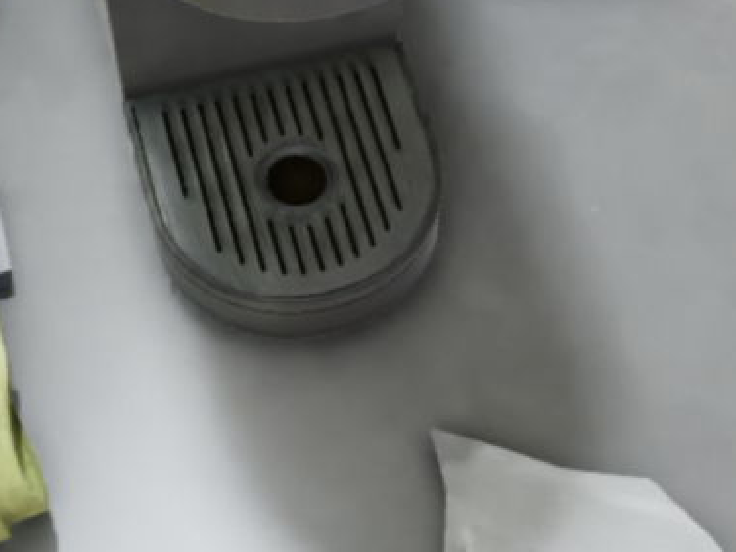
Seen from the camera, point (190, 36) lies at a depth of 57.9 cm.
Looking through the camera, point (55, 214) is about 61.3 cm away.
Relative to the camera, point (341, 441) sits at a depth of 57.5 cm.
